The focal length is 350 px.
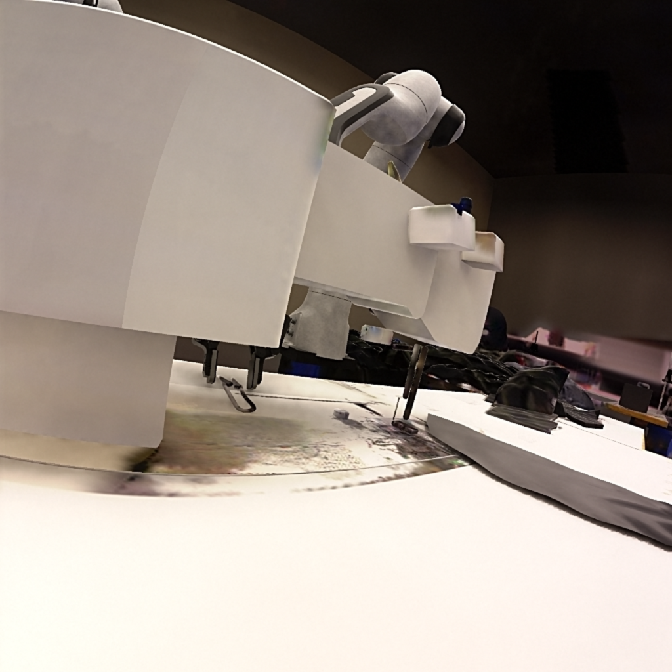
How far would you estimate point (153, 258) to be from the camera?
143 mm

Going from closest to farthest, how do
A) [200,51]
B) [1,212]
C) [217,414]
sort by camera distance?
[1,212]
[200,51]
[217,414]

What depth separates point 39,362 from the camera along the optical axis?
0.157 m

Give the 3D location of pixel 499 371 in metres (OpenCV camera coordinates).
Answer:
(0.573, 0.126, 1.122)

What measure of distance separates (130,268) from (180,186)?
0.148 ft

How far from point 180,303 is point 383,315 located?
0.272 metres

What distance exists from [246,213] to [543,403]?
0.899m

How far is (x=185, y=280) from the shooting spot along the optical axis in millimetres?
154

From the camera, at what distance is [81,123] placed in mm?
104

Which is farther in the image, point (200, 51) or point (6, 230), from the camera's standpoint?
point (200, 51)

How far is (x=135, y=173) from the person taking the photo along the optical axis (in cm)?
12.7

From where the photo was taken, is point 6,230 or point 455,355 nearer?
point 6,230

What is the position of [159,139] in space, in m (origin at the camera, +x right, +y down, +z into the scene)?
(-0.082, -0.092, 0.129)

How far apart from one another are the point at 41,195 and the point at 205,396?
281mm

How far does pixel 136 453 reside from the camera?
0.640ft

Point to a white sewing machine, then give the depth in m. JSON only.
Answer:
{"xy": [116, 216], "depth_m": 0.127}

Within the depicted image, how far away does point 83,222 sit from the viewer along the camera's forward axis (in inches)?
4.67

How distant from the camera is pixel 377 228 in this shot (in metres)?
0.284
